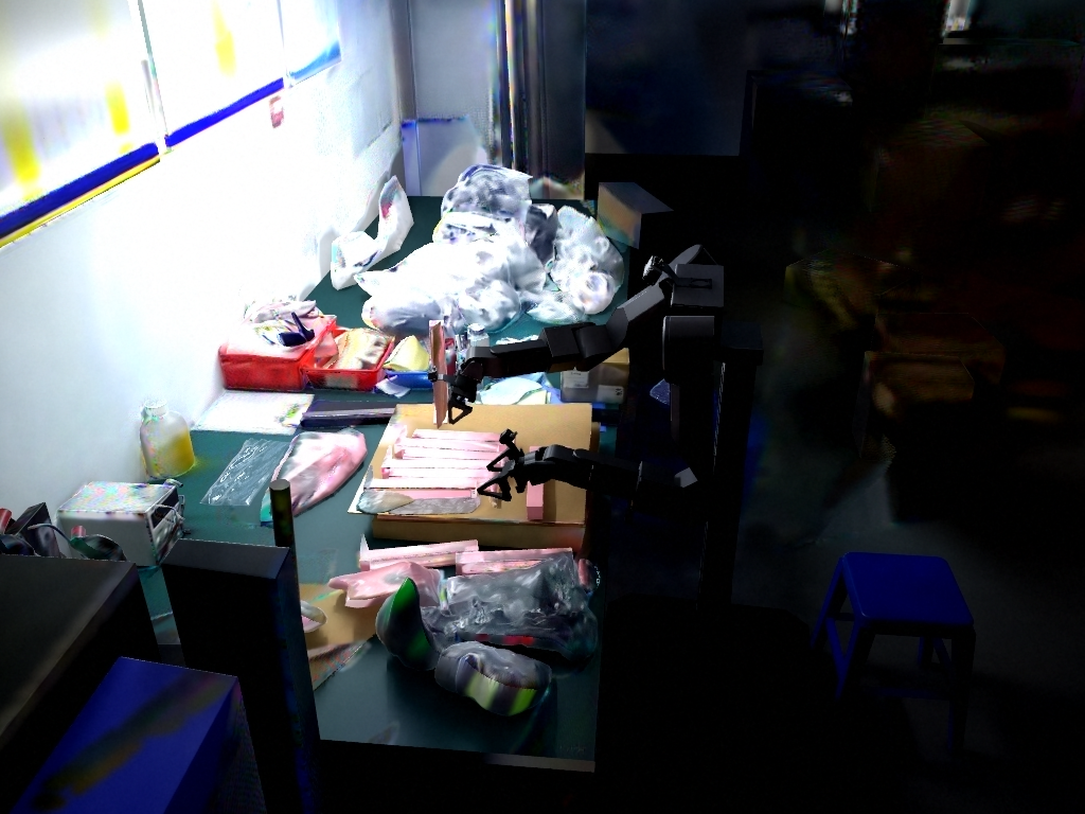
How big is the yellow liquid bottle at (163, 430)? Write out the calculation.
Actual size ≈ 22.0 cm
Edges: (156, 398), (173, 476)
Apparent size = √((173 − 156)² + (476 − 398)²) = 80 px
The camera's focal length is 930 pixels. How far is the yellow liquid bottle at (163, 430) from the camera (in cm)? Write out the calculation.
Distance from the camera = focal length × actual size / apparent size = 930 × 22.0 / 80 = 255.8 cm
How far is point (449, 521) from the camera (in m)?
2.267
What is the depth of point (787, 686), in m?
2.570
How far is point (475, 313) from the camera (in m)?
3.398
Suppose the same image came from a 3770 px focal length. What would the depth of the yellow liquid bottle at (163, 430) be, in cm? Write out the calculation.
Distance from the camera = focal length × actual size / apparent size = 3770 × 22.0 / 80 = 1036.8 cm
